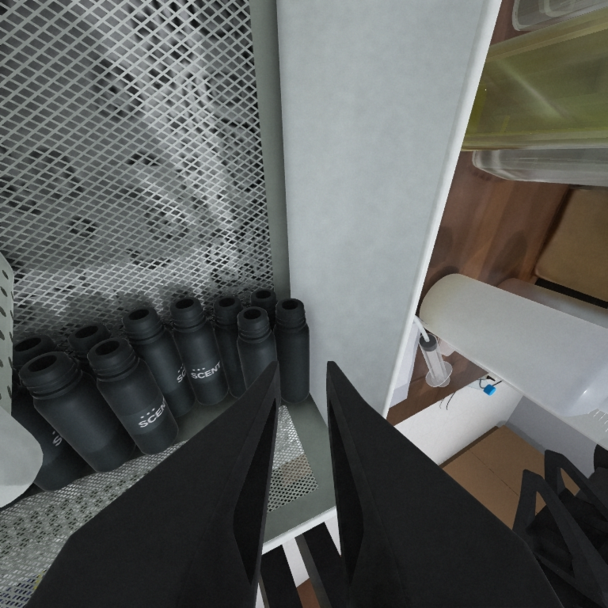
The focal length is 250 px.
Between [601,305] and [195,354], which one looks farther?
[601,305]

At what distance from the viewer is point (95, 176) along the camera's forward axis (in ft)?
0.380

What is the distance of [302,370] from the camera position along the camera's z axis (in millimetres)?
172

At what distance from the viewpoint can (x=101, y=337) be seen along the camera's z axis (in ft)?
0.446

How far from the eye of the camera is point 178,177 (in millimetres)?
130

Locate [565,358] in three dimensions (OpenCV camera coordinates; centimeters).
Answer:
(18.8, 3.9, 18.3)

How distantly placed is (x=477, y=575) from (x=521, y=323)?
238 millimetres

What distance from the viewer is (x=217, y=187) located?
13.8cm

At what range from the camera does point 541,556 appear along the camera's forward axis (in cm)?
23.0

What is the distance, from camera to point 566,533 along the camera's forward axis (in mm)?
212

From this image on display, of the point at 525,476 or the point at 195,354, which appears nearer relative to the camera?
the point at 195,354

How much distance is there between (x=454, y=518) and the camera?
3.8cm

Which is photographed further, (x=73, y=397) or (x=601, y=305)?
(x=601, y=305)

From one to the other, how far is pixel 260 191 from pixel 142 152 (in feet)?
0.195

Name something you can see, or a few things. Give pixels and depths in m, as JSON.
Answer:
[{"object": "white mesh tray", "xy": [361, 123], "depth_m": 0.076}, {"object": "white squeeze bottle", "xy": [552, 353], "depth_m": 0.189}, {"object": "clear syringe", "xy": [435, 366], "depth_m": 0.330}, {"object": "black bottle", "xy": [289, 322], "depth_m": 0.151}]

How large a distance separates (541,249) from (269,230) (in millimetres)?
413

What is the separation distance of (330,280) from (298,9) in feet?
0.337

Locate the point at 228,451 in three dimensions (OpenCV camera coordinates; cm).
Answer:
(-1.6, 3.0, 5.2)
